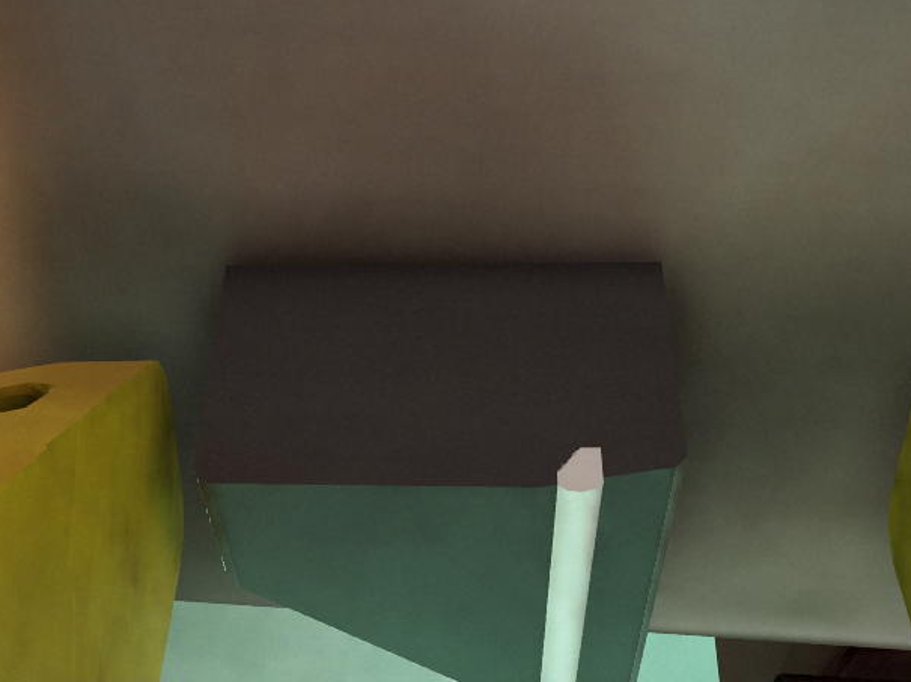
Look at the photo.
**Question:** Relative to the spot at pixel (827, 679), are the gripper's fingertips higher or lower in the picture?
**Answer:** Higher.

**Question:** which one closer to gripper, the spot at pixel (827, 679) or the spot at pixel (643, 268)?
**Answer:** The spot at pixel (643, 268).

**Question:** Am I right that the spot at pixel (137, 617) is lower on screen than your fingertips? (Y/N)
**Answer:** Y.

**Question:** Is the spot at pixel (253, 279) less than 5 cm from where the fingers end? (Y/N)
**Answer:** Y.

